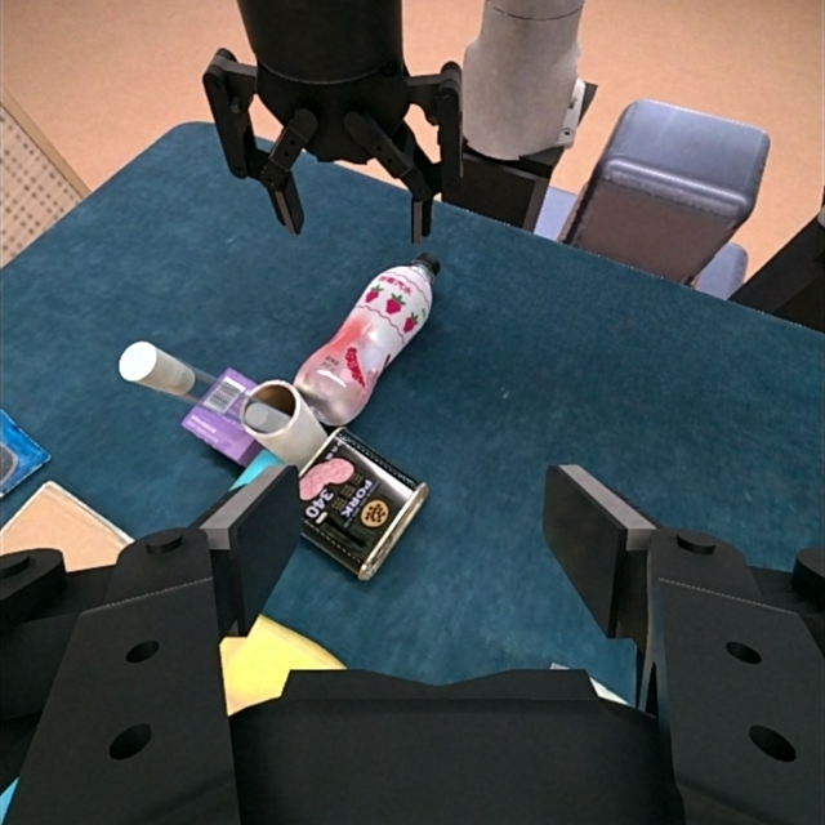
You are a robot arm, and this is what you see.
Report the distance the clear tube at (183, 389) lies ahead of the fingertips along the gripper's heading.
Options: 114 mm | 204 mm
114 mm
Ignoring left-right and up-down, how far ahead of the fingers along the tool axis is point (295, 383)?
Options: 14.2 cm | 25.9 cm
25.9 cm
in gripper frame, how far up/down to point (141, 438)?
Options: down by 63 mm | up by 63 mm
down by 63 mm
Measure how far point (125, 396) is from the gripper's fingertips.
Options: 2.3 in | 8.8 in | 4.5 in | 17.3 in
17.3 in
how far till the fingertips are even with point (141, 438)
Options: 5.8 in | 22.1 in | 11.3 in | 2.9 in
11.3 in
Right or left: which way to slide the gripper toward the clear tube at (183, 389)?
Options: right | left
left
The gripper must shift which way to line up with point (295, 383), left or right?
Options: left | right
left
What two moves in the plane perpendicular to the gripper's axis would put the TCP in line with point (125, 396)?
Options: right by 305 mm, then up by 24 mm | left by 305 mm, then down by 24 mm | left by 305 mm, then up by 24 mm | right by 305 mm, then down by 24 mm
left by 305 mm, then down by 24 mm
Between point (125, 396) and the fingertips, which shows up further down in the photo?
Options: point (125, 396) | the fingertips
the fingertips
